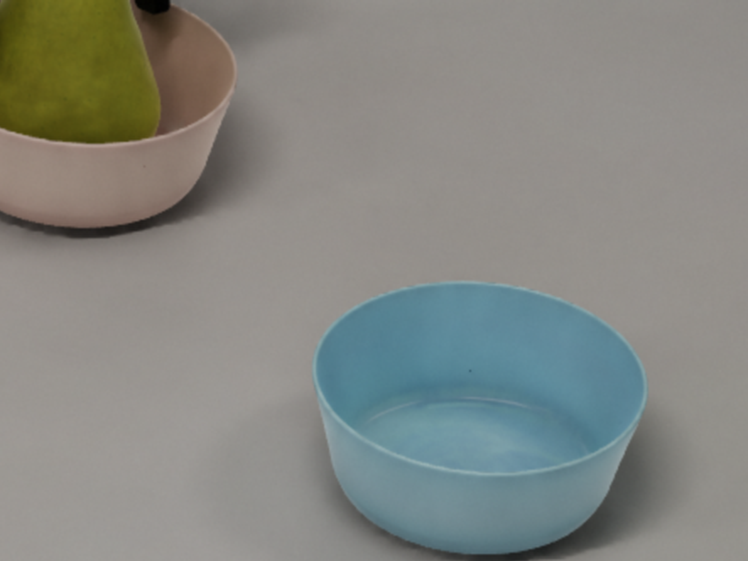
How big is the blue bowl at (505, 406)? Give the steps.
Actual size ≈ 11.6 cm
Opposite edges: (322, 417), (641, 417)
Size in the image = 641 - 322 = 319 px
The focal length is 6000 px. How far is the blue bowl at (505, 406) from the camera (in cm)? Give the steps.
Distance = focal length × actual size / size in the image = 6000 × 11.6 / 319 = 218.2 cm
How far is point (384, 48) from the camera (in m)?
2.373
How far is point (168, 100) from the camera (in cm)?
231.0
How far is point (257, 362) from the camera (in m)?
2.195
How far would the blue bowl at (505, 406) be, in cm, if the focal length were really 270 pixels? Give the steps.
Distance = focal length × actual size / size in the image = 270 × 11.6 / 319 = 9.8 cm
